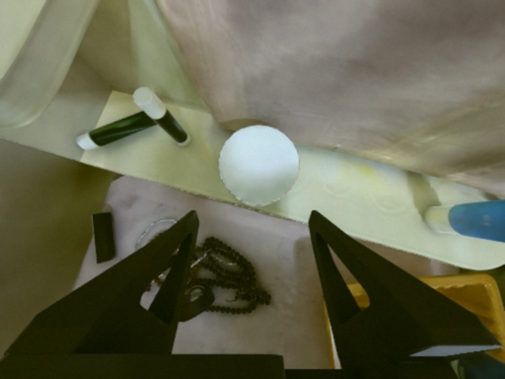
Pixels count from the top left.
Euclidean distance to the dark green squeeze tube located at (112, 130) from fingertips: 18.2 centimeters
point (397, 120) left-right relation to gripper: right
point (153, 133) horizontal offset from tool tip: left 11.8 centimeters
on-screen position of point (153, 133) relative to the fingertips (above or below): above
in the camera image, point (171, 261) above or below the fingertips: below
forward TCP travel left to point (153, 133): 10.9 centimeters
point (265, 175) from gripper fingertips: 3.2 centimeters
